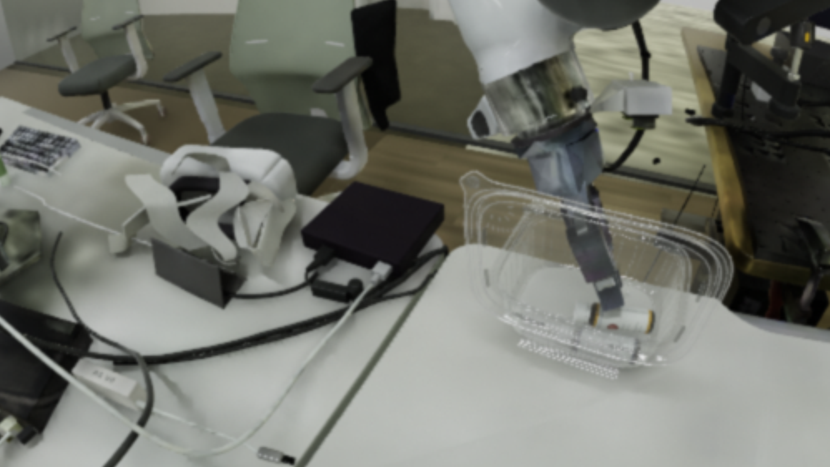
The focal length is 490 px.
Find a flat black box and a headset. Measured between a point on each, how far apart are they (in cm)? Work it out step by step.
Flat black box: pixel (346, 223), depth ≈ 55.5 cm
Headset: pixel (213, 201), depth ≈ 49.1 cm
Gap across the image ≈ 14.0 cm
Depth gap = 55.5 - 49.1 = 6.4 cm
Distance = √(gap across the image² + depth gap²) = √(14.0² + 6.4²) = 15.4 cm
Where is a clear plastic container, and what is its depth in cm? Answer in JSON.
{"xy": [569, 294], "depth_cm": 32.2}
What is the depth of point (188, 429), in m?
0.344
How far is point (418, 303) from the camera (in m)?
0.482
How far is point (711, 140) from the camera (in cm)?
73.6
